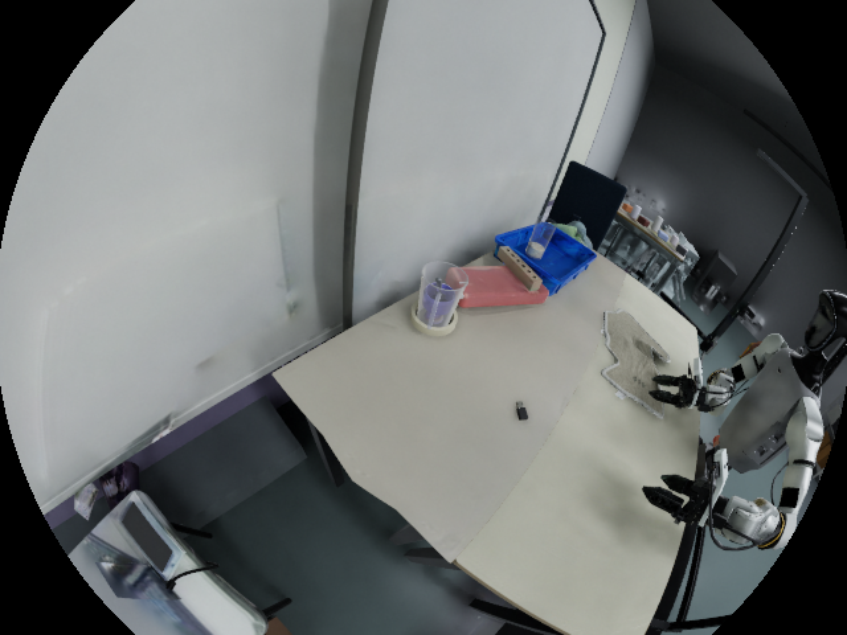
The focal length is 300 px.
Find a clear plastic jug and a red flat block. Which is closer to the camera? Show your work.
Clear plastic jug: at (433, 298), depth: about 53.0 cm
Red flat block: at (483, 283), depth: about 66.8 cm
Compare the depths: 53.0 < 66.8
Answer: clear plastic jug
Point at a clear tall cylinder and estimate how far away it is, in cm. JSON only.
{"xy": [540, 228], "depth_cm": 82.1}
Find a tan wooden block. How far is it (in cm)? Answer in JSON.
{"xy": [534, 283], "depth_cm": 66.7}
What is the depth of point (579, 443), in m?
0.45
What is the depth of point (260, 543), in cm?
73.9
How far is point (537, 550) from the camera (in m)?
0.31
